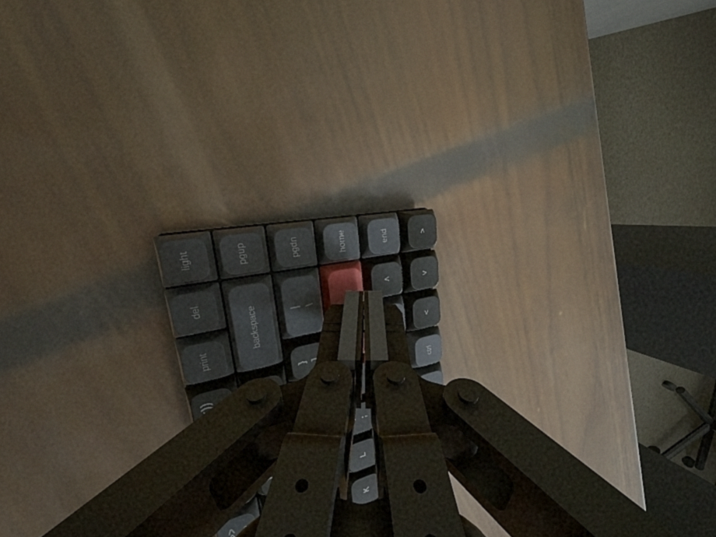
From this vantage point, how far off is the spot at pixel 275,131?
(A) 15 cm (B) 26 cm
(A) 15 cm
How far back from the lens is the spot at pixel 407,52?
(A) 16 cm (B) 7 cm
(A) 16 cm
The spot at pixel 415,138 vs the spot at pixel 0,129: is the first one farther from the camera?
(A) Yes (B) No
(A) Yes
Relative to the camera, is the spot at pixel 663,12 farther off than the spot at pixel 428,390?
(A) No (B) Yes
(B) Yes
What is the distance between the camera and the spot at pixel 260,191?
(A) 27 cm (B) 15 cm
(B) 15 cm
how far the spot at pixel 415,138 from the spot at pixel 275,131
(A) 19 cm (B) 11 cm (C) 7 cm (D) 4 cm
(C) 7 cm
